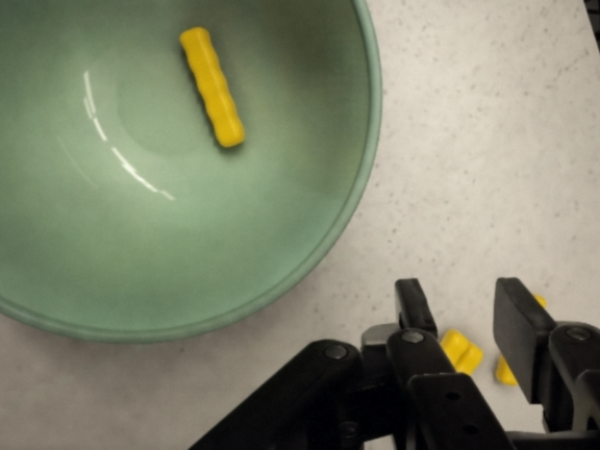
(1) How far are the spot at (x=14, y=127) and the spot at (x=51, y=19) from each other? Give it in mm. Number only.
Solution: 47
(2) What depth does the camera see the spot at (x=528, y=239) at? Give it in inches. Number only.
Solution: 11.1
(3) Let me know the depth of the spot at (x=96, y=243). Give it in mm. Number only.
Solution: 228
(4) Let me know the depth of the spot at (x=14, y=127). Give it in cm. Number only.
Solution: 22.4
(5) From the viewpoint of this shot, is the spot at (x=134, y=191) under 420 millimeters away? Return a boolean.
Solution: true
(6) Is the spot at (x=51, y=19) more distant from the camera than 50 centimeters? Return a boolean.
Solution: false
